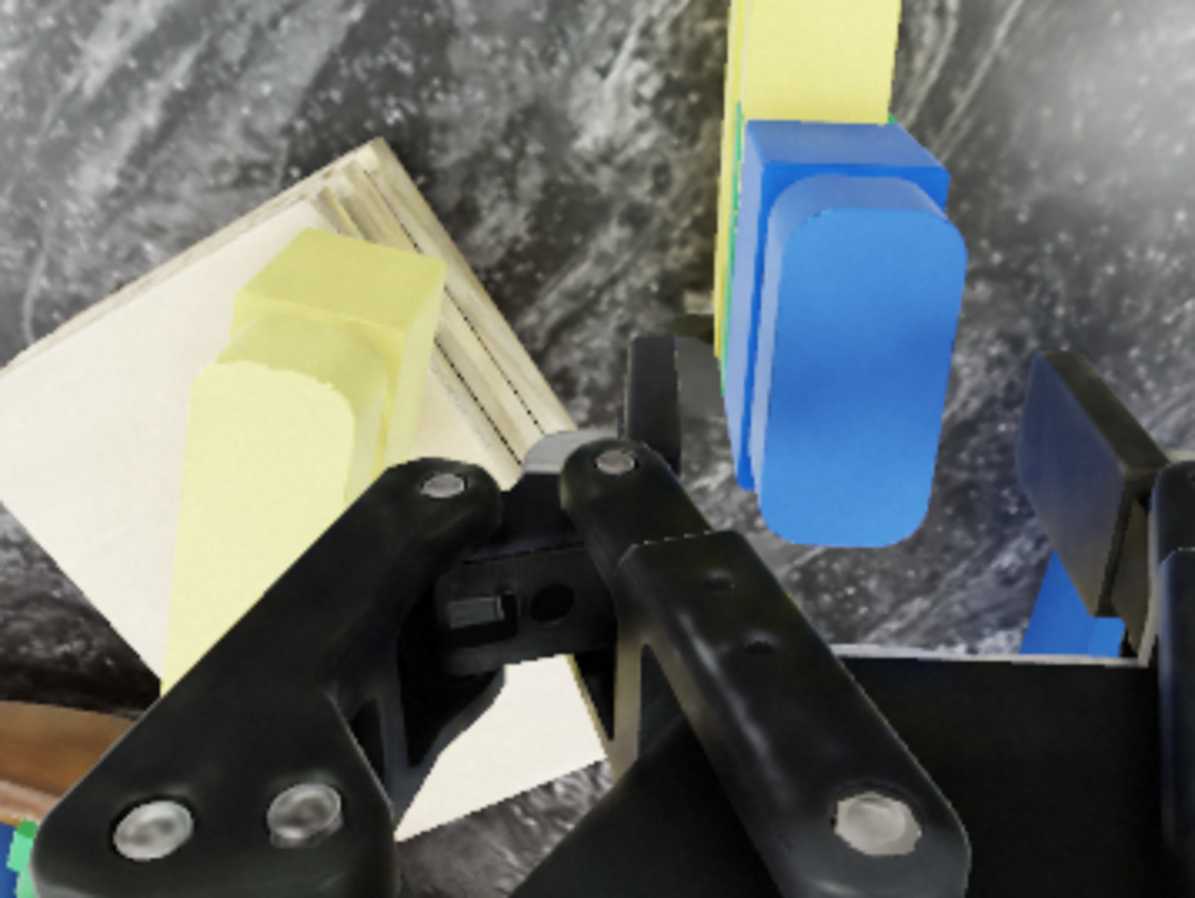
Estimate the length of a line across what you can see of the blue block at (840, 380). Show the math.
Real size ≈ 7.9 cm
Opposite edges: (828, 547), (860, 123)
Size in pixels = √((860 - 828)² + (547 - 123)²) = 425 px
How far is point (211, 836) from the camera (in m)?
0.075
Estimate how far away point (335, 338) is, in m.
0.193
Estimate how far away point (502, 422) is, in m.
0.273
